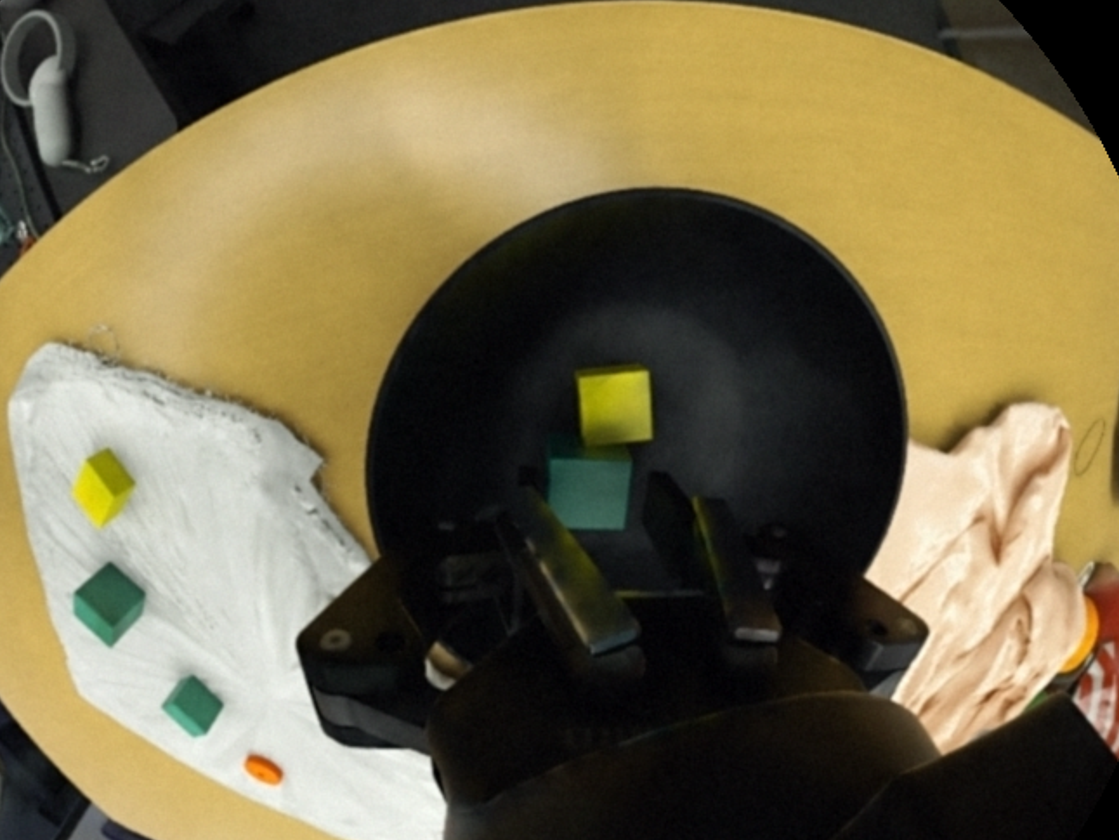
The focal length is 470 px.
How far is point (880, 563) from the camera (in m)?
0.183
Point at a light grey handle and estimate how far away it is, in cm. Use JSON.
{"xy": [66, 155], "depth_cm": 20.4}
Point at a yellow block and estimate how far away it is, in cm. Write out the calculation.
Location: (609, 419)
Endpoints: (611, 366), (618, 442)
Size in the image = √((618 − 611)² + (442 − 366)²) = 76 px
True size ≈ 2.8 cm
Distance = focal length × true size ÷ size in the image = 470 × 2.8 ÷ 76 = 17.3 cm
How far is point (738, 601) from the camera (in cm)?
7.6
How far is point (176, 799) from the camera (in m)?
0.418
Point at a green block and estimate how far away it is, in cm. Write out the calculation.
Location: (571, 472)
Endpoints: (581, 529), (591, 446)
Size in the image = √((591 − 581)² + (529 − 446)²) = 84 px
True size ≈ 3.0 cm
Distance = focal length × true size ÷ size in the image = 470 × 3.0 ÷ 84 = 16.8 cm
